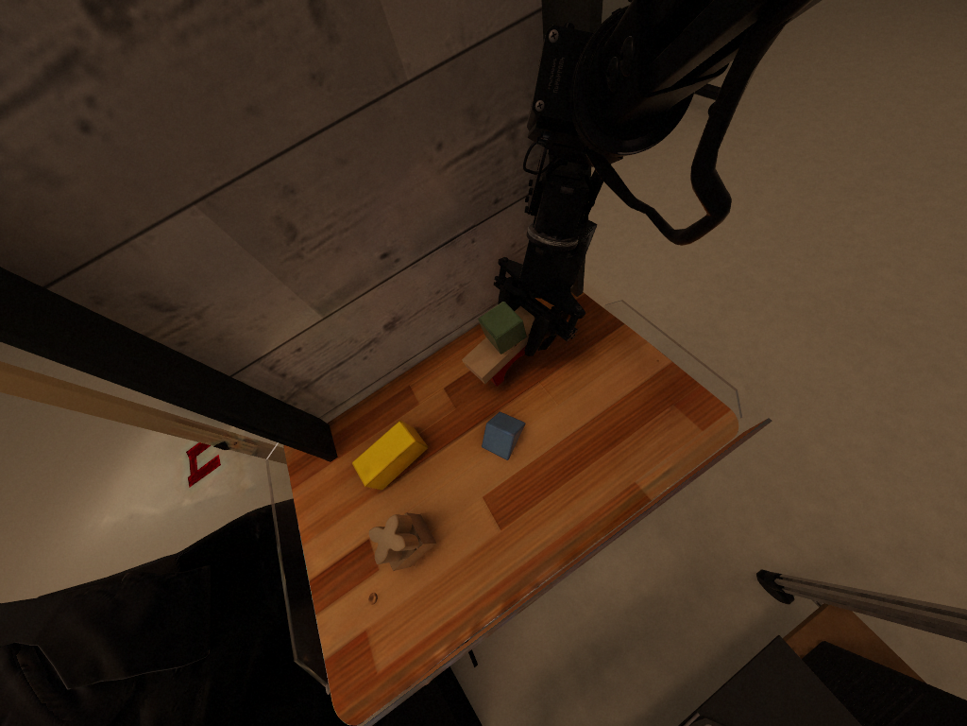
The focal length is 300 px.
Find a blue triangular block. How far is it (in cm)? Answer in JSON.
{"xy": [505, 437], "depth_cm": 27.5}
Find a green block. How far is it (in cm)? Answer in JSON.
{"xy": [503, 337], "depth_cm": 25.5}
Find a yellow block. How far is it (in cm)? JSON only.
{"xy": [391, 453], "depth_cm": 27.8}
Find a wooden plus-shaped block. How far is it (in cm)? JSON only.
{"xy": [398, 525], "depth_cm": 22.3}
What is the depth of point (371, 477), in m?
0.271
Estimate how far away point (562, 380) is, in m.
0.306
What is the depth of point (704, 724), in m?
0.167
